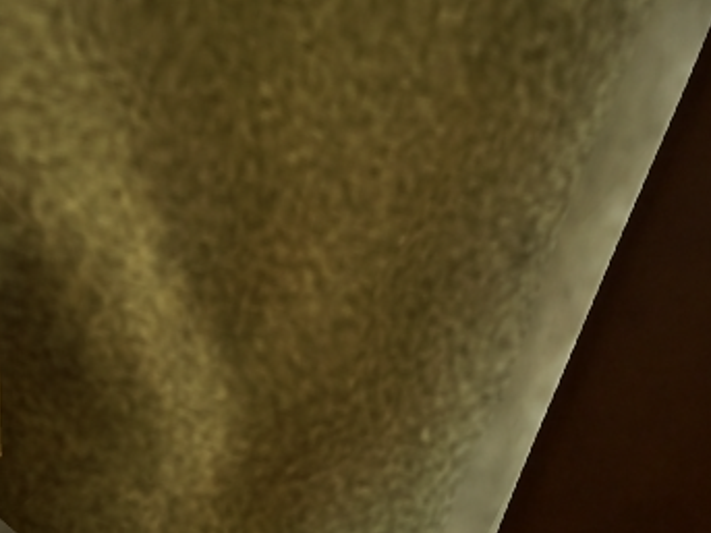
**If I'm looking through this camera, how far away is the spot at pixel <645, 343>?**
10.2cm

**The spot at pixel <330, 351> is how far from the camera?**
9.0cm

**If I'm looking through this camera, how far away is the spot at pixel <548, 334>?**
9.4cm

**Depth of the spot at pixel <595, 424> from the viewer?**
10.6cm

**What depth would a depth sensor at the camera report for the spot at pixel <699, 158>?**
9.5cm

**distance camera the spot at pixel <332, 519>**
9.5cm

